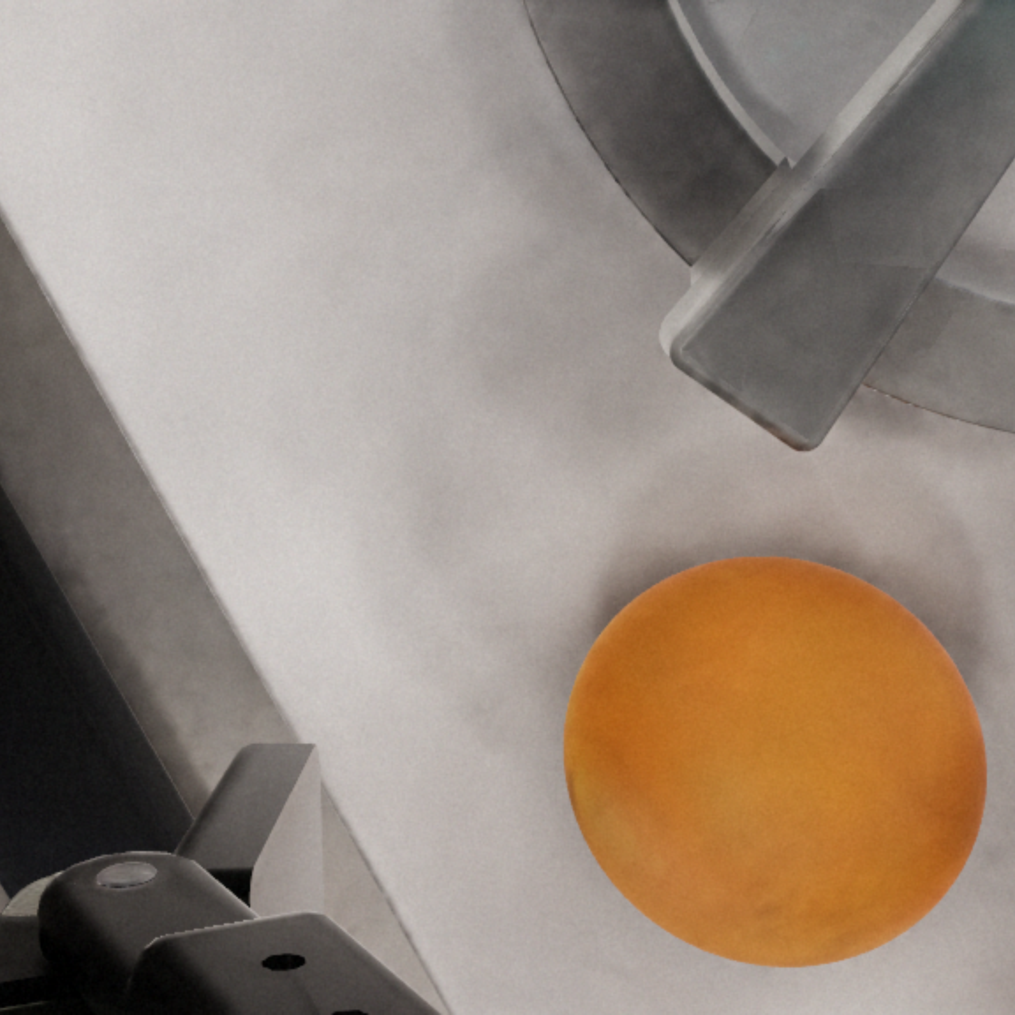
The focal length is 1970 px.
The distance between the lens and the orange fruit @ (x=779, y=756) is 7 inches.
